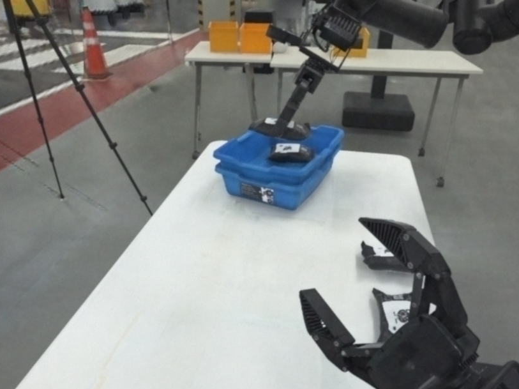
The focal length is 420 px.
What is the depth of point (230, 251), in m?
0.858
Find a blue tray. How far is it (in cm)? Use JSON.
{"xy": [281, 196], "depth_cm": 97.8}
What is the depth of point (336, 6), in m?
0.924
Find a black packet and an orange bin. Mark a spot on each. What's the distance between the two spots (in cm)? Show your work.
Black packet: pixel (290, 132), depth: about 93.2 cm
Orange bin: pixel (223, 31), depth: about 268.8 cm
Offset in the image plane: about 98.6 cm
Depth offset = 268.8 - 93.2 = 175.6 cm
Straight-line distance = sqrt(offset in the image plane^2 + depth offset^2) = sqrt(98.6^2 + 175.6^2) = 201.4 cm
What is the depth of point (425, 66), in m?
2.450
